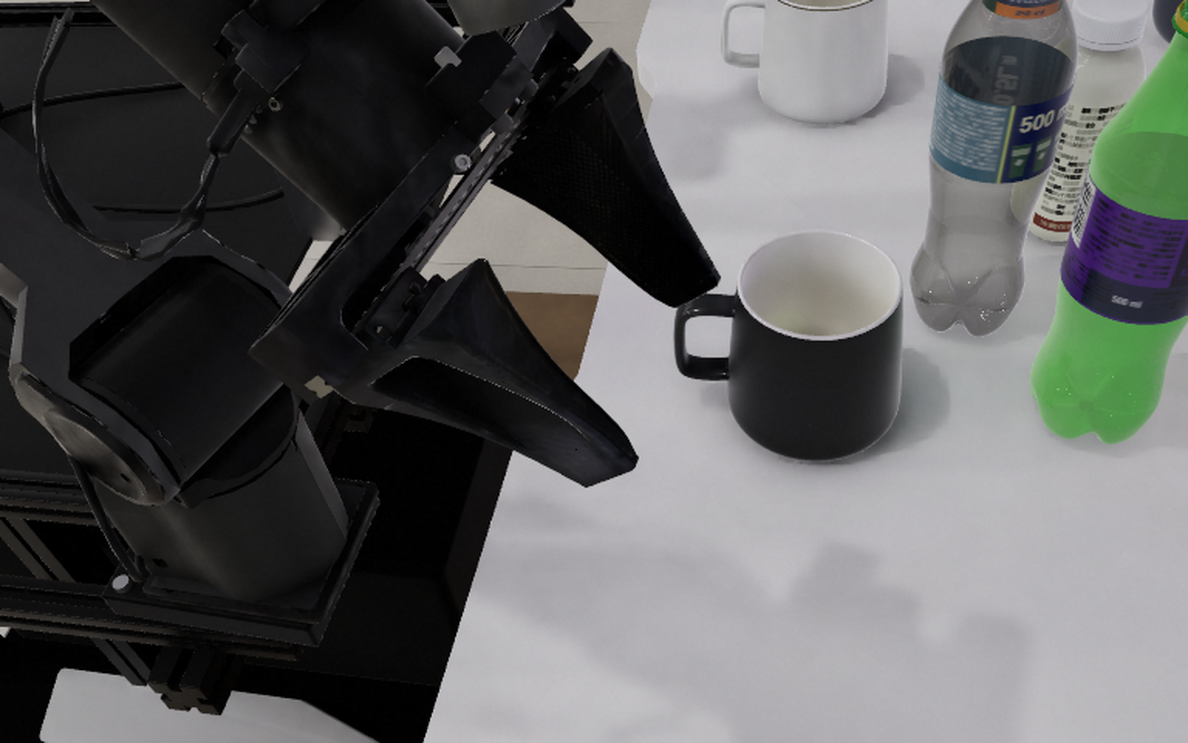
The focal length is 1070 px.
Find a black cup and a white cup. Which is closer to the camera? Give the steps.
Black cup: pixel (798, 397), depth ≈ 53.4 cm
White cup: pixel (805, 56), depth ≈ 74.2 cm
Comparison: 53.4 < 74.2
Closer to the camera: black cup
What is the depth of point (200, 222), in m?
0.252
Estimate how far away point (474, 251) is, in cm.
182.7
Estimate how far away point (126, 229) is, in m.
0.427
